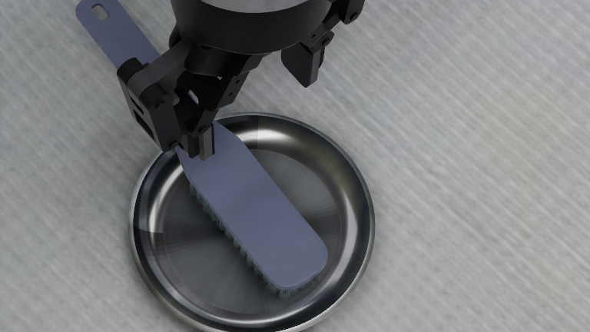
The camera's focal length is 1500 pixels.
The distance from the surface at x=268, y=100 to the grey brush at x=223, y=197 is 0.090 metres.
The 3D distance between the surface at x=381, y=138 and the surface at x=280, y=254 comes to 0.111 metres.
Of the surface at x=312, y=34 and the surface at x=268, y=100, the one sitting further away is the surface at x=268, y=100.
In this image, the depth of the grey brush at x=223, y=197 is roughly 0.835 metres.
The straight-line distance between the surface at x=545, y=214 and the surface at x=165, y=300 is 0.227 metres.
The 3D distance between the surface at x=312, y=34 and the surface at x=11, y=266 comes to 0.244 metres.
